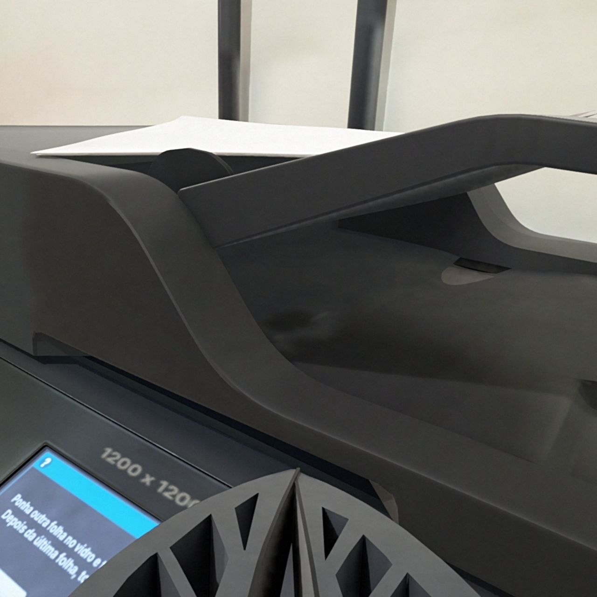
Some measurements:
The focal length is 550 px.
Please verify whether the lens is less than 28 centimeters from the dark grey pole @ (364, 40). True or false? false
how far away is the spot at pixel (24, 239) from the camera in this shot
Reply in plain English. The spot at pixel (24, 239) sits about 19.5 centimeters away.
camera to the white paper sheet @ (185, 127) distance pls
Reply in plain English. I'd estimate 39.6 centimeters.
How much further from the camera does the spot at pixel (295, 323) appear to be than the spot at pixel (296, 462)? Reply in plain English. The spot at pixel (295, 323) sits 8.2 centimeters further back.
